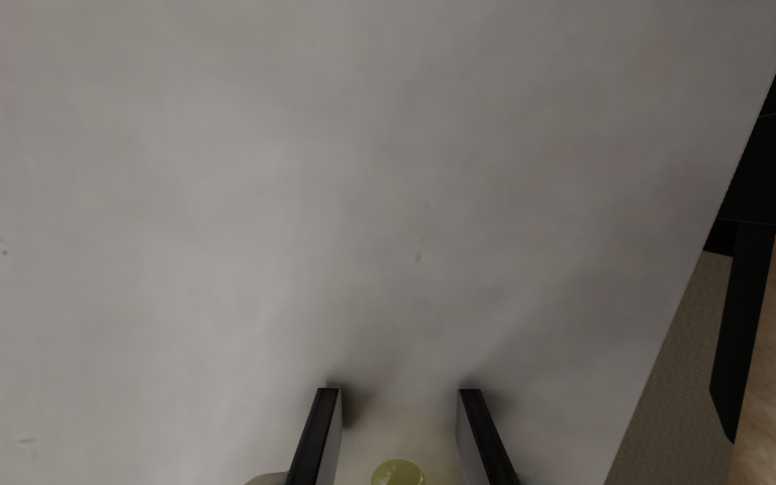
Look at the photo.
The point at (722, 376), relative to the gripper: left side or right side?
right

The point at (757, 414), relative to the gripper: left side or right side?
right

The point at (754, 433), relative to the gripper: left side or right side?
right

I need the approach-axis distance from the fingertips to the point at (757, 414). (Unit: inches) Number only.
3

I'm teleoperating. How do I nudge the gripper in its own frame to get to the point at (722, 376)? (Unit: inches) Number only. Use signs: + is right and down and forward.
(12, 4, 5)

